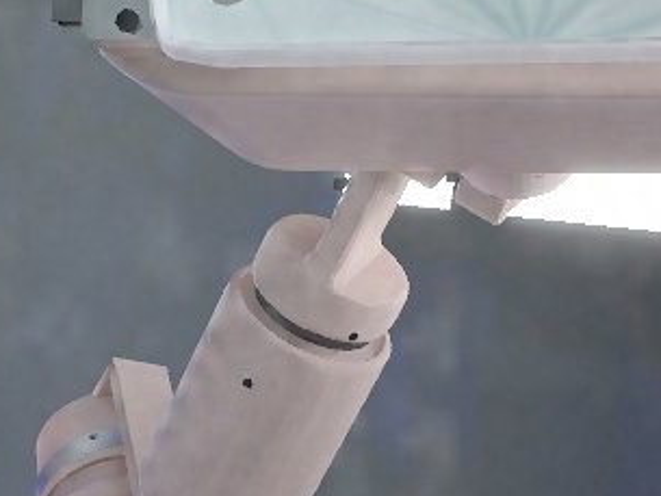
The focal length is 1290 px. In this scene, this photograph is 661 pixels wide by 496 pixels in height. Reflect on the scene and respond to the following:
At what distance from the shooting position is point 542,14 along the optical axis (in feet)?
0.36

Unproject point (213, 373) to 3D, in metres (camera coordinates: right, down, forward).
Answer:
(-0.042, 0.045, 0.477)

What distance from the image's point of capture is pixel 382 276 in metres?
0.48

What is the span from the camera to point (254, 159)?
295mm

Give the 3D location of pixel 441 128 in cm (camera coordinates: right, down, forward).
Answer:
(2.1, -2.2, 24.1)

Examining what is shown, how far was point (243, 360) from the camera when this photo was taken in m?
0.47

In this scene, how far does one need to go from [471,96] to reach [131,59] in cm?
5.6

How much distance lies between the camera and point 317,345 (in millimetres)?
466

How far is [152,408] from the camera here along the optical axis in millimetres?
617

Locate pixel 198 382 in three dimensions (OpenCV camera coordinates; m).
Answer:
(-0.048, 0.049, 0.484)

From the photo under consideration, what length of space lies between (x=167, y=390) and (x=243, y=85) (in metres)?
0.44

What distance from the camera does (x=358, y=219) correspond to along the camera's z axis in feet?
1.45

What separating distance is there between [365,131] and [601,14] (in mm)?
140

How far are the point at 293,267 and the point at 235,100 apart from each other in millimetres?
237

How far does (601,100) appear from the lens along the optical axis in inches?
8.19

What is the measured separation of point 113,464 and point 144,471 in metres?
0.10

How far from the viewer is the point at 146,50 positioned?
0.687 feet
